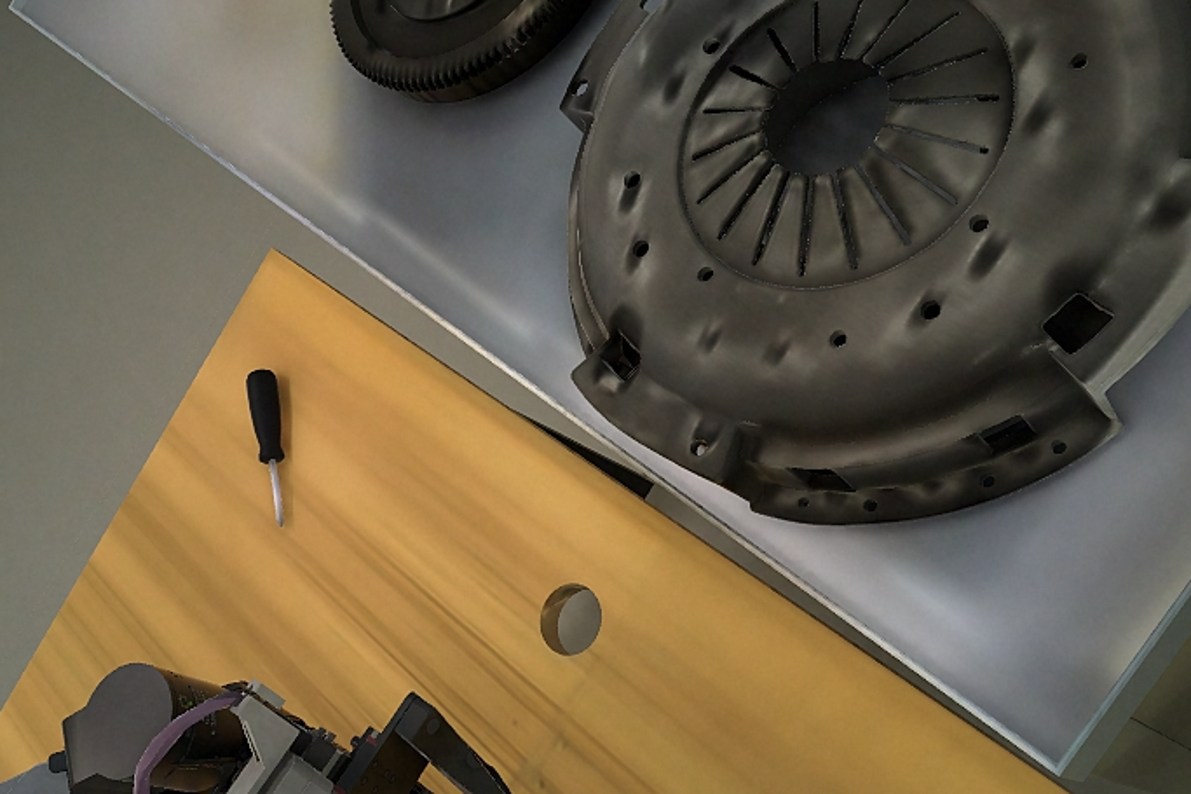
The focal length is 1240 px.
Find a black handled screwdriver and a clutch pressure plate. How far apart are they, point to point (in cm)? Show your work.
Black handled screwdriver: pixel (265, 428), depth ≈ 110.3 cm
Clutch pressure plate: pixel (1080, 212), depth ≈ 62.4 cm
Gap across the image ≈ 51.8 cm
Depth gap = 110.3 - 62.4 = 47.9 cm
Distance = sqrt(gap across the image^2 + depth gap^2) = sqrt(51.8^2 + 47.9^2) = 70.6 cm
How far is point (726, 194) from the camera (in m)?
0.745
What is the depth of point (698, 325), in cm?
73.2
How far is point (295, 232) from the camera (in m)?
2.337
